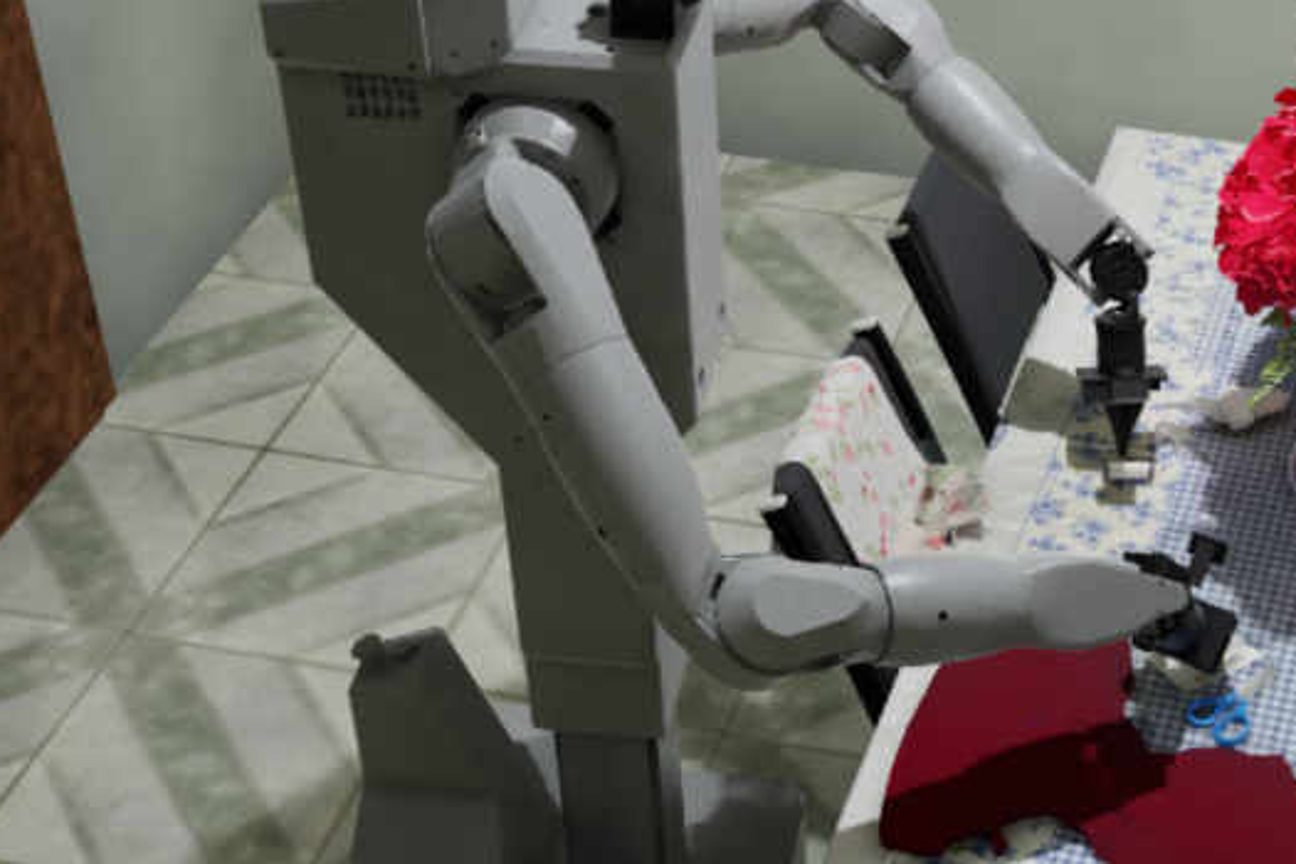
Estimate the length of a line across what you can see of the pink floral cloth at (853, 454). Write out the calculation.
Real size: about 21.6 cm
Edge pixels: (804, 411), (945, 535)
Size in the image = sqrt((945 - 804)^2 + (535 - 411)^2) = 188 px
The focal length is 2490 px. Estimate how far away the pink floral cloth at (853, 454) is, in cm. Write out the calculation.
Distance = focal length * real size / size in the image = 2490 * 21.6 / 188 = 286.1 cm
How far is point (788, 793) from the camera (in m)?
3.312
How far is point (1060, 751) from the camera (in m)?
2.544
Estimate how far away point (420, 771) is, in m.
2.968
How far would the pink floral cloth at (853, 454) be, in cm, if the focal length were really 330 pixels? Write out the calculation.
Distance = focal length * real size / size in the image = 330 * 21.6 / 188 = 37.9 cm
